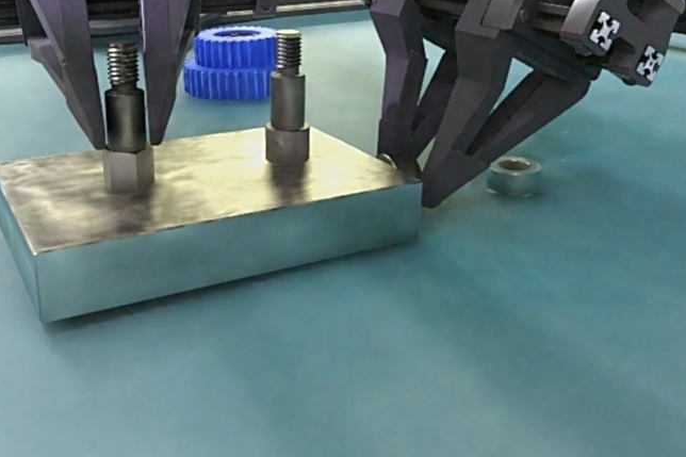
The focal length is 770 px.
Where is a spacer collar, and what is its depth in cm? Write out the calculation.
Position in the image: (515, 182)
Endpoints: (486, 175), (541, 175)
Size in the image = 541 − 486 = 55 px
Real size ≈ 2.5 cm
Depth = focal length × real size ÷ size in the image = 770 × 2.5 ÷ 55 = 35.0 cm
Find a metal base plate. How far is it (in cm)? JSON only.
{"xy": [249, 209], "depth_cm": 27.5}
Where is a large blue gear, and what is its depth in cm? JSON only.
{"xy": [218, 86], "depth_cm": 53.2}
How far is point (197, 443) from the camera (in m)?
0.200
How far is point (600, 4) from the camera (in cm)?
26.6
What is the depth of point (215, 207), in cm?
27.7
